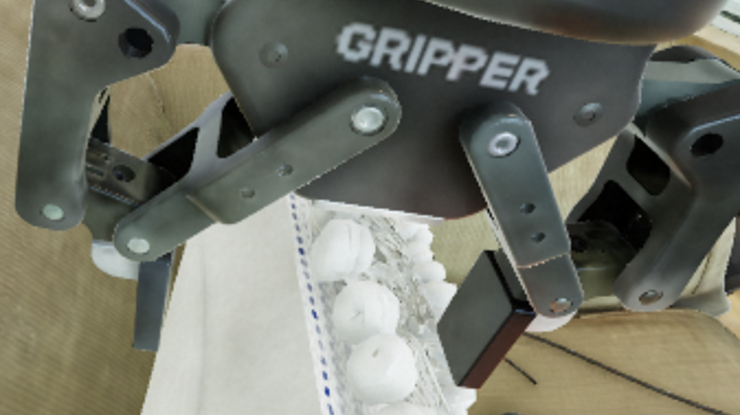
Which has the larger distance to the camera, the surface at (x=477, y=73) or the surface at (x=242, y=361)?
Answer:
the surface at (x=242, y=361)
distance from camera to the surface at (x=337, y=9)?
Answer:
approximately 81 mm
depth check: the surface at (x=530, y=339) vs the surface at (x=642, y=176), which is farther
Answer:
the surface at (x=530, y=339)
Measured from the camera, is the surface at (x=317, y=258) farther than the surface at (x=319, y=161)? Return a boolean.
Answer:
true
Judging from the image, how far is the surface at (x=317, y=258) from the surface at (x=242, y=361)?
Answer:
approximately 36 mm
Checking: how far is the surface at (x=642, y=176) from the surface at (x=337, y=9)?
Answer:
approximately 92 mm
